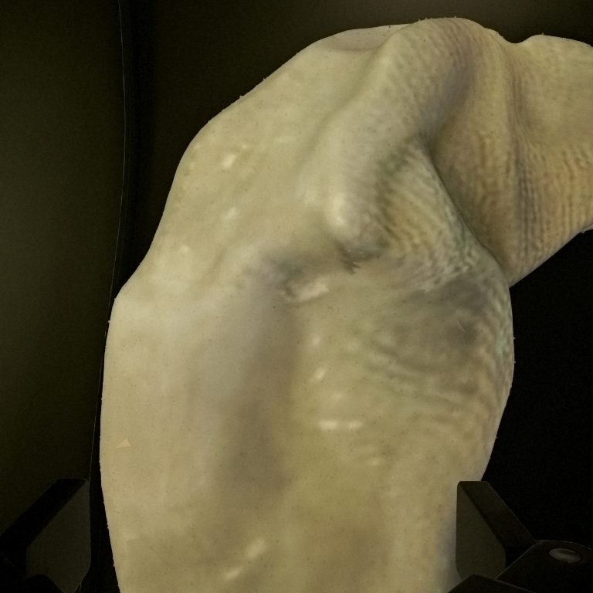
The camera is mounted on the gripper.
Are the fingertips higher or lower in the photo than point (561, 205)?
lower
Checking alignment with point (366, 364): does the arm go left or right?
right
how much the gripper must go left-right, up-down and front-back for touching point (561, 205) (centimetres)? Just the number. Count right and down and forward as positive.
(8.6, -7.6, 4.2)
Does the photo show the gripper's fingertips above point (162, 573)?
yes
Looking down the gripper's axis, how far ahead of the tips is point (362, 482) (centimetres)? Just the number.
3.7
